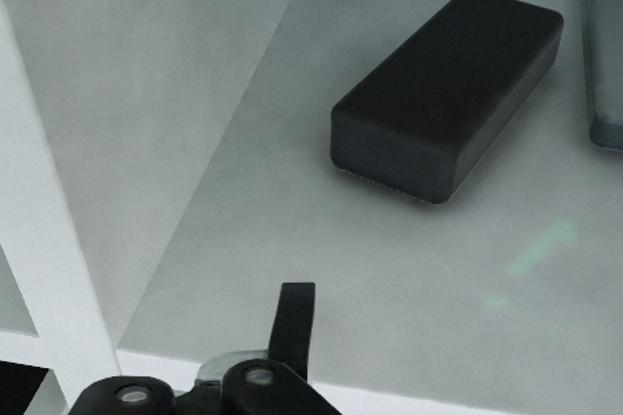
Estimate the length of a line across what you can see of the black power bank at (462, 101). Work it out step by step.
Physical span ~ 4.8 cm
Opposite edges: (395, 49), (502, 132)
Apparent span = sqrt((502 - 395)**2 + (132 - 49)**2) = 135 px
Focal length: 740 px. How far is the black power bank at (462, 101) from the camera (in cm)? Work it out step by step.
Depth = focal length * physical span / apparent span = 740 * 4.8 / 135 = 26.3 cm
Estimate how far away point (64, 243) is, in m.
0.167
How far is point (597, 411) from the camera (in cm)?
18.6
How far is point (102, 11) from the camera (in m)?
0.163
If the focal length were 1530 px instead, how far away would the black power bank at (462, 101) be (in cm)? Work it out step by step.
Depth = focal length * physical span / apparent span = 1530 * 4.8 / 135 = 54.4 cm
